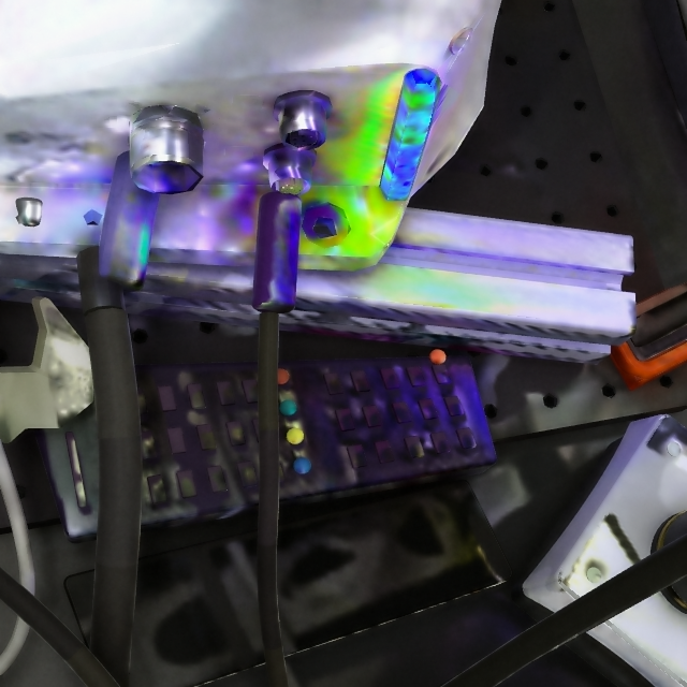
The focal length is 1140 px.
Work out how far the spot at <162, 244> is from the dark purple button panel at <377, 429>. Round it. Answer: Approx. 10 centimetres.
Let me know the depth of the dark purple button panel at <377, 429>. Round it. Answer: Approx. 41 centimetres.
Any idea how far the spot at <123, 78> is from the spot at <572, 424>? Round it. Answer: Approx. 22 centimetres.
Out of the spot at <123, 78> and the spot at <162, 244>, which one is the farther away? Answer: The spot at <162, 244>.
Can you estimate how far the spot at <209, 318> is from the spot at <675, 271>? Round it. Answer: Approx. 21 centimetres.
